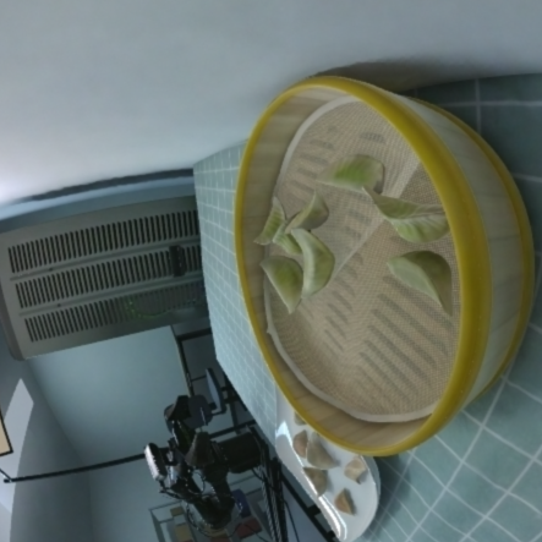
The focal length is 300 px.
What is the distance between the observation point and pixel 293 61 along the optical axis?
133 millimetres

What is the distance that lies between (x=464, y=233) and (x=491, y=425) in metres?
0.143

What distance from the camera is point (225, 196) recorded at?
0.549 meters

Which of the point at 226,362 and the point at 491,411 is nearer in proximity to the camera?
the point at 491,411

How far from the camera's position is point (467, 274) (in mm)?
86

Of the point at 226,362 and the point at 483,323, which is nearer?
the point at 483,323

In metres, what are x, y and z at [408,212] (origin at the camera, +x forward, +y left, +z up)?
(0.133, -0.066, 0.029)

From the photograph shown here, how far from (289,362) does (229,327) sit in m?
0.423

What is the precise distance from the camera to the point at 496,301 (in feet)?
0.305

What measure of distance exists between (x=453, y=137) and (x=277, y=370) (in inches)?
9.74

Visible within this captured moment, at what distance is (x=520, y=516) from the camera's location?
0.104 meters

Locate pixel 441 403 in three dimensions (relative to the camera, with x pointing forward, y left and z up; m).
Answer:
(0.101, -0.070, -0.054)

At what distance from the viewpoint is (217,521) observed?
0.623 meters

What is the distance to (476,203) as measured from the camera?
9.0 cm

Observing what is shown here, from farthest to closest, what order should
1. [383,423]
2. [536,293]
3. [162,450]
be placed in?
1. [162,450]
2. [383,423]
3. [536,293]

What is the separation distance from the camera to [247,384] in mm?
648

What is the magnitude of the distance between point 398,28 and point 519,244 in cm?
10.9
